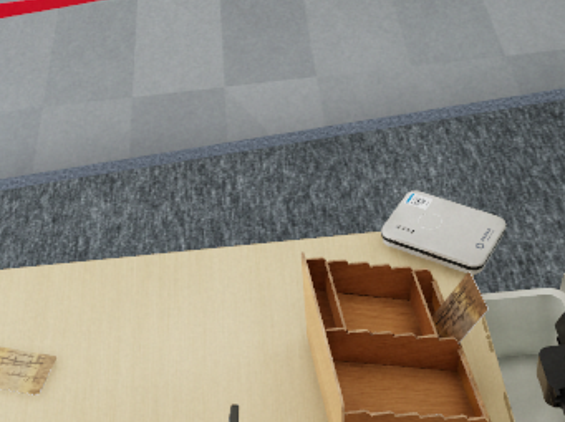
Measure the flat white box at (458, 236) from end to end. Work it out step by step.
Real span ≈ 12.4 cm
Edge pixels: (392, 214), (495, 249)
Apparent span = sqrt((495 - 392)^2 + (249 - 214)^2) = 109 px
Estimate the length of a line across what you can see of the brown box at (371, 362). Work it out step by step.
Real span ≈ 14.2 cm
Edge pixels: (316, 376), (456, 341)
Apparent span = sqrt((456 - 316)^2 + (376 - 341)^2) = 144 px
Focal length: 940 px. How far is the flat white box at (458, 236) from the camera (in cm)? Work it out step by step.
Depth = focal length * real span / apparent span = 940 * 12.4 / 109 = 106.9 cm
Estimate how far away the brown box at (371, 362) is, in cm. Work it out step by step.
Depth = focal length * real span / apparent span = 940 * 14.2 / 144 = 92.7 cm
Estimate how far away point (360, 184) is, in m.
2.22
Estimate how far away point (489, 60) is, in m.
2.50
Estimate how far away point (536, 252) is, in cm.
202.0
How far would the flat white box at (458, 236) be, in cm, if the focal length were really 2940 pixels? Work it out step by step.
Depth = focal length * real span / apparent span = 2940 * 12.4 / 109 = 334.5 cm
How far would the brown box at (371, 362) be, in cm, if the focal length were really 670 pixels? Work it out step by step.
Depth = focal length * real span / apparent span = 670 * 14.2 / 144 = 66.1 cm
